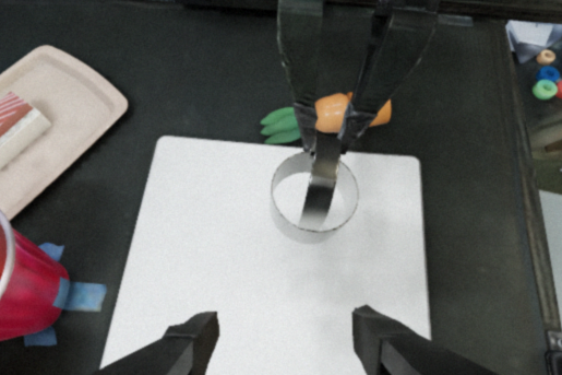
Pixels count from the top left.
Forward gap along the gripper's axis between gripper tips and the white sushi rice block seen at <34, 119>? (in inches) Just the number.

9.7

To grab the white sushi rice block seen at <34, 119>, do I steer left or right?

left

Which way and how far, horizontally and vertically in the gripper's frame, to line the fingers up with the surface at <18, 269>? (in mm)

168 to the left, 29 down

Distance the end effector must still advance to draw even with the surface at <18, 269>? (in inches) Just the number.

3.0

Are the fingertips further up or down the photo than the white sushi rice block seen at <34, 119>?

down

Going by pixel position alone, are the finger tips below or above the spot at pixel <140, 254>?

below

